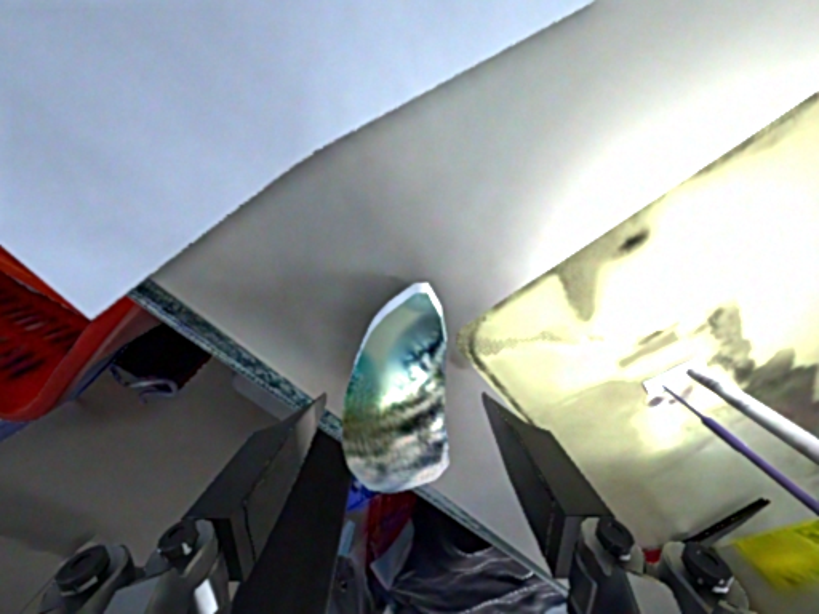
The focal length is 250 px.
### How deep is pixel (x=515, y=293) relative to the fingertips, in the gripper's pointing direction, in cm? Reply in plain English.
The remaining forward travel before the fingers are even with pixel (x=515, y=293) is 1.1 cm.

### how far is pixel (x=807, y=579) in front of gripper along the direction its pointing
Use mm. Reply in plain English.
Along the gripper's pointing direction, pixel (x=807, y=579) lies ahead of the fingertips by 35 mm.

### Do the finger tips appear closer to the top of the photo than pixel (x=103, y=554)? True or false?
True.

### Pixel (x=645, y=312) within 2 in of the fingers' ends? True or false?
False.

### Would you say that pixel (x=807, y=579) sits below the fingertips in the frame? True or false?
True.

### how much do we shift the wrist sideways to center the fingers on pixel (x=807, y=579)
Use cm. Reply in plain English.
The arm's lateral step to align the jaws with pixel (x=807, y=579) is 31.2 cm right.

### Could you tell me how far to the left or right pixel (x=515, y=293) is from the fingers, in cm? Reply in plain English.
Lining my fingers up with pixel (x=515, y=293) takes a sideways move of 5.2 cm right.

